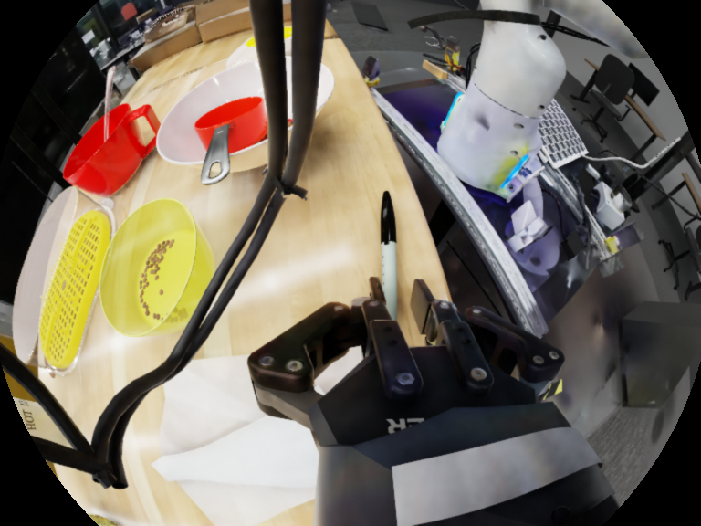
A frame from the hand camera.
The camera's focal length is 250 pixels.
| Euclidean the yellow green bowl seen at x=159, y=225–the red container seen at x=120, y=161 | 14.1 cm |
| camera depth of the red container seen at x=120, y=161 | 20.4 cm |
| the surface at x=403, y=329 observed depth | 17.9 cm |
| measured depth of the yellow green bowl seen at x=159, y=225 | 19.2 cm |
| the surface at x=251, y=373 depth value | 7.8 cm |
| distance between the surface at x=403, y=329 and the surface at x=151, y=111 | 38.9 cm |
